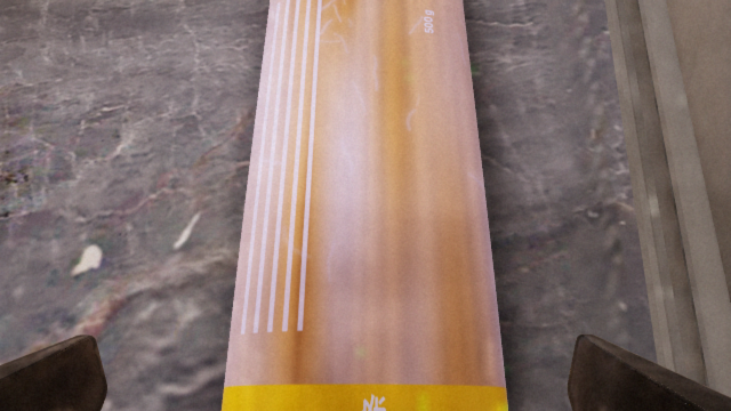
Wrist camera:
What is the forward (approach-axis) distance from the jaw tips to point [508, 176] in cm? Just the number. 9.4
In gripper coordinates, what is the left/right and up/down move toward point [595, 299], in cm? 8.0 to the right, 2.6 down
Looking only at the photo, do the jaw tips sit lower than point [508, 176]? yes
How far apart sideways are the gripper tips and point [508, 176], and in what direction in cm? 5.8 to the right
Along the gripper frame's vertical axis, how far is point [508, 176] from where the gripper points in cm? 0.5 up
